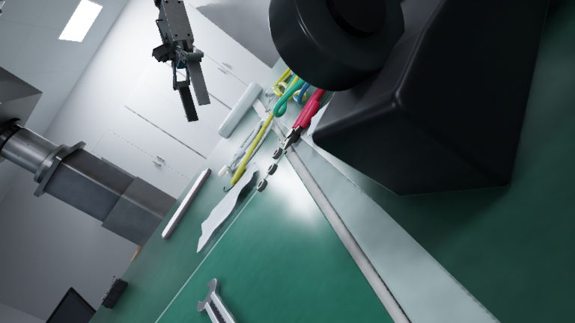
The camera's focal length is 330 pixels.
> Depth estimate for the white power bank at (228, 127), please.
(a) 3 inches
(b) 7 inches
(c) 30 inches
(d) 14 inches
c
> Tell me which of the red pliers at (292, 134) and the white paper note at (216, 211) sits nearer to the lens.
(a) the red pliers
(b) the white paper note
a
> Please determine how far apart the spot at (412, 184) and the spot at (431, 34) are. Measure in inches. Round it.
2 inches
